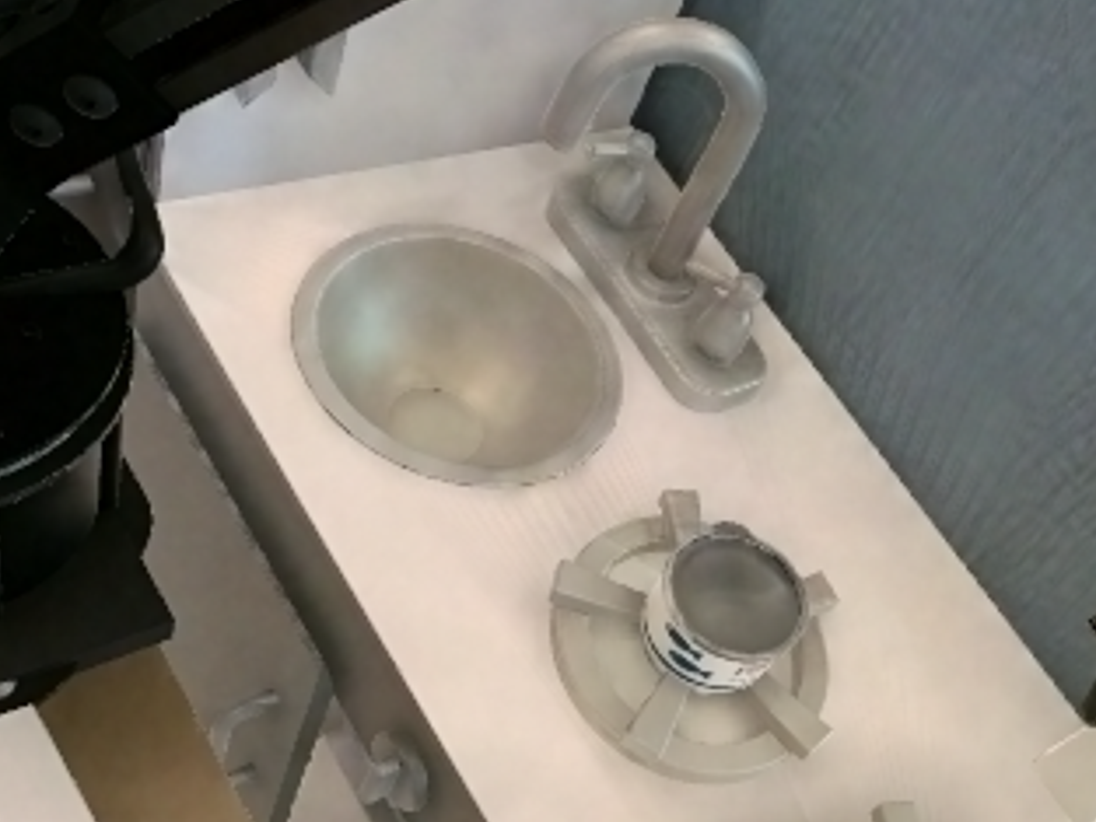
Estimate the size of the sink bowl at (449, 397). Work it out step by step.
Real size: about 16.2 cm
Edge pixels: (304, 279), (612, 433)
Size in pixels = sqrt((612 - 304)^2 + (433 - 279)^2) = 344 px
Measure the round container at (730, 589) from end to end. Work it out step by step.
Real size: about 7.1 cm
Edge pixels: (663, 667), (778, 552)
Size in pixels = sqrt((778 - 663)^2 + (667 - 552)^2) = 163 px
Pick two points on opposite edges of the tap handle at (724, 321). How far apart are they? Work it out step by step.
Real size: about 4.6 cm
Edge pixels: (724, 272), (724, 362)
Size in pixels = 362 - 272 = 90 px
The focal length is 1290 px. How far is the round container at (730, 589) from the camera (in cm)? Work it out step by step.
Depth = focal length * real size / size in pixels = 1290 * 7.1 / 163 = 56.2 cm
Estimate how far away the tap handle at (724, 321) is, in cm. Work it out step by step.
Depth = focal length * real size / size in pixels = 1290 * 4.6 / 90 = 65.9 cm
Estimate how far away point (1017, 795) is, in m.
0.603
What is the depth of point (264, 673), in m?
0.637
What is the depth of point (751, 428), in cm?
66.8
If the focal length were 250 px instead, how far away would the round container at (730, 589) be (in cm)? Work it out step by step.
Depth = focal length * real size / size in pixels = 250 * 7.1 / 163 = 10.9 cm
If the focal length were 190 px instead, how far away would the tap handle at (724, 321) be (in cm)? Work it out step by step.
Depth = focal length * real size / size in pixels = 190 * 4.6 / 90 = 9.7 cm
